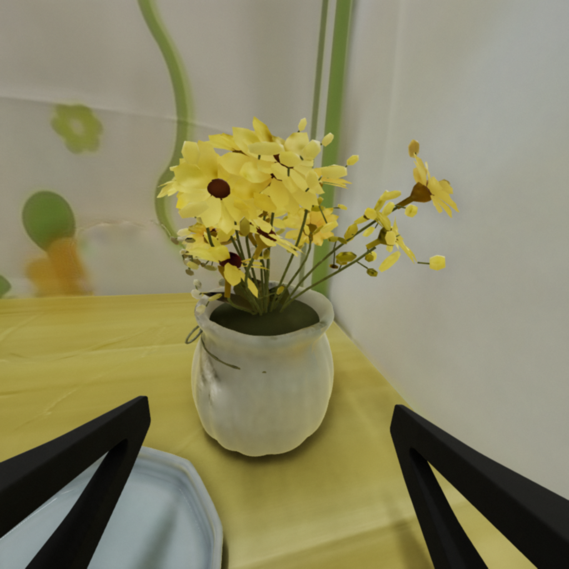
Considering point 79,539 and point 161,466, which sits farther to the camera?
point 161,466

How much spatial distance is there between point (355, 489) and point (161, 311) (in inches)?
10.80

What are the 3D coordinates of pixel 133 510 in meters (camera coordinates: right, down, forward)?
(-0.070, 0.105, 0.115)

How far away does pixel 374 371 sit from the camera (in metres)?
0.222

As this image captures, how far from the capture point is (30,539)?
0.342 feet

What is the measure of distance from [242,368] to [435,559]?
0.093 meters

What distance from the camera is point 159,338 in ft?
0.837

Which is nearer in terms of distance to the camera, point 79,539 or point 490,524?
point 79,539

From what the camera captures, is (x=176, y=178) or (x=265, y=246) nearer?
(x=176, y=178)

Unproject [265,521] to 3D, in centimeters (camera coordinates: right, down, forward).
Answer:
(-0.9, 11.1, 11.6)

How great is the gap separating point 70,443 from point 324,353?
0.115 m

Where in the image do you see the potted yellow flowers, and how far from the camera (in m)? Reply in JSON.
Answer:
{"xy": [282, 395], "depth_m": 0.125}

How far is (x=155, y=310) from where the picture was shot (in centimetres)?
31.2

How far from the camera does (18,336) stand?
24.6 centimetres

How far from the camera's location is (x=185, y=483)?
0.124m

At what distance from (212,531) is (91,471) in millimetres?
71

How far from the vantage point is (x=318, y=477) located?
0.444ft

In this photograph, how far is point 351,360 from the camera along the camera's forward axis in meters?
0.235
